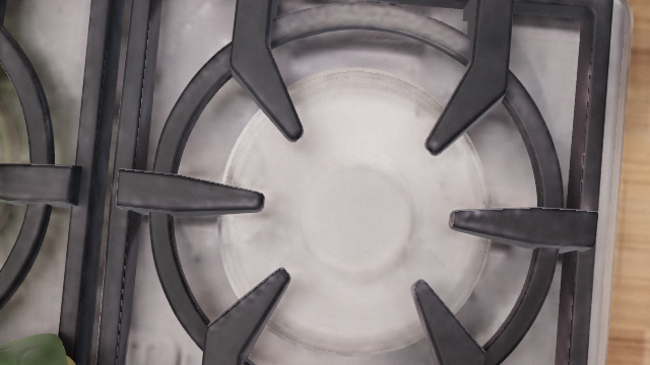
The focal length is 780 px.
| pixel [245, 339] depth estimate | 8 inches |
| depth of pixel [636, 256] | 9 inches |
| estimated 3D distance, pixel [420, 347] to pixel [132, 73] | 4 inches |
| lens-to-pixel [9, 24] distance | 9 inches |
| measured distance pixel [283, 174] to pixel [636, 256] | 4 inches |
